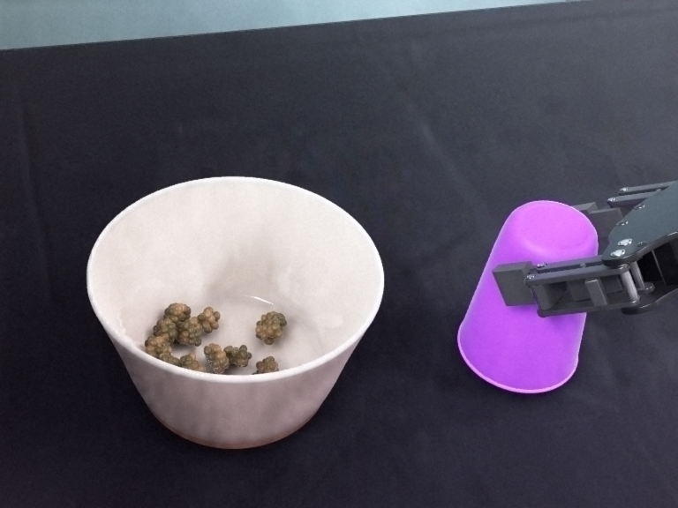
range to point (77, 349)	18 inches
point (401, 155) or point (337, 249) farther away	point (401, 155)
spatial distance point (346, 474) to point (77, 349)	6 inches
distance from camera to point (238, 96)	25 inches
distance from point (401, 155) to point (337, 249)	7 inches
farthest of point (346, 474) and point (658, 338)	point (658, 338)
3D dist point (439, 79) to point (238, 96)	6 inches
point (439, 79) depth (from camera)	27 inches
